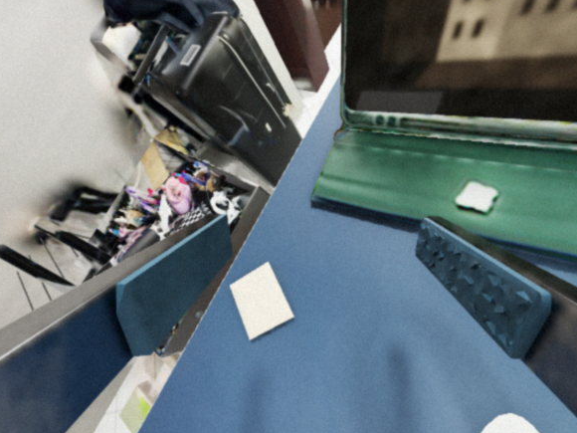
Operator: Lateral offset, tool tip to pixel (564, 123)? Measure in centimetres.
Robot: right: 14.3cm
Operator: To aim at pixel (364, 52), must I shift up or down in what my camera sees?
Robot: up
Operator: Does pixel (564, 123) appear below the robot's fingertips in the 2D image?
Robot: no
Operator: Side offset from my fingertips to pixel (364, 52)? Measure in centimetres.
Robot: right: 3.0cm
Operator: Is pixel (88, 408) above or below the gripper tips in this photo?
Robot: below
